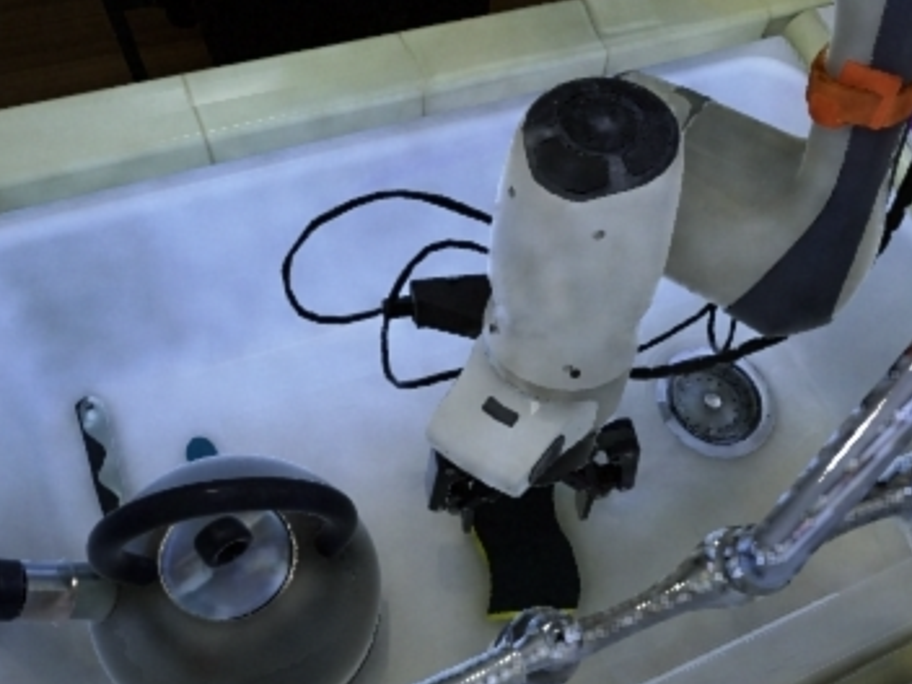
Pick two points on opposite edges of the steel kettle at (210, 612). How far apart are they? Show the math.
Actual size ~ 18.6 cm
Opposite edges: (111, 679), (359, 513)
Size in pixels = sqrt((359 - 111)**2 + (679 - 513)**2) = 298 px
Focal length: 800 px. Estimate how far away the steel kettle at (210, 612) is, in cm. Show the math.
Depth = focal length * actual size / size in pixels = 800 * 18.6 / 298 = 49.9 cm
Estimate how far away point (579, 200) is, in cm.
33.6
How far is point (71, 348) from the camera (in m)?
0.621
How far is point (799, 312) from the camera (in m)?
0.407
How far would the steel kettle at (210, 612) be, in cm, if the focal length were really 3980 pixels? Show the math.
Depth = focal length * actual size / size in pixels = 3980 * 18.6 / 298 = 248.4 cm
